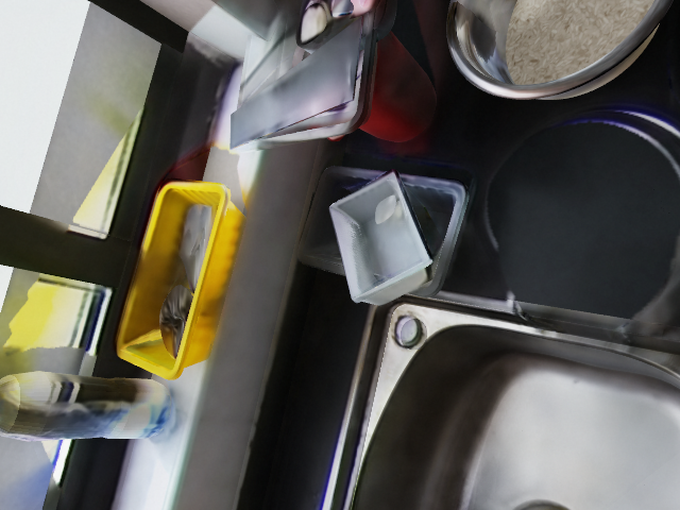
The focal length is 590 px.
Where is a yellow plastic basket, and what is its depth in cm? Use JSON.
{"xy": [209, 302], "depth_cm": 64.9}
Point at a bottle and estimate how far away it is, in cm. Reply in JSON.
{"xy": [86, 412], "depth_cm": 60.3}
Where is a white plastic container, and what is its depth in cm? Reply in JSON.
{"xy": [376, 251], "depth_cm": 68.8}
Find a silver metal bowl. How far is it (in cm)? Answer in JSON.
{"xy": [481, 19], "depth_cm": 66.0}
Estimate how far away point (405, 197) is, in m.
0.65
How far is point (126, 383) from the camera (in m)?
0.66
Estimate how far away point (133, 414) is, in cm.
64.6
